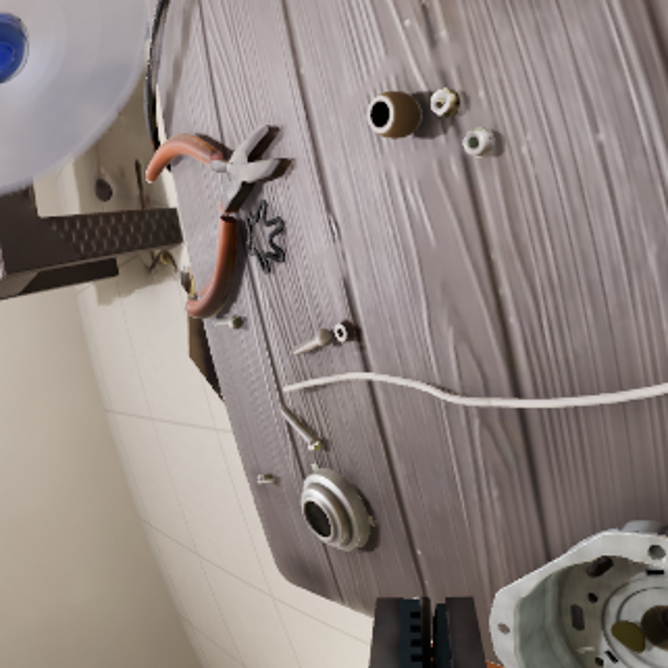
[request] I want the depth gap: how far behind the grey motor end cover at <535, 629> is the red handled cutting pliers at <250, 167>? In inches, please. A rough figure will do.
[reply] about 3 inches
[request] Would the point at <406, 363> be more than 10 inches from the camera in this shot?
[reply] no
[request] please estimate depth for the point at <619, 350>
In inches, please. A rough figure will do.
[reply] about 6 inches
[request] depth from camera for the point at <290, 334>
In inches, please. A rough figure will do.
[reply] about 10 inches
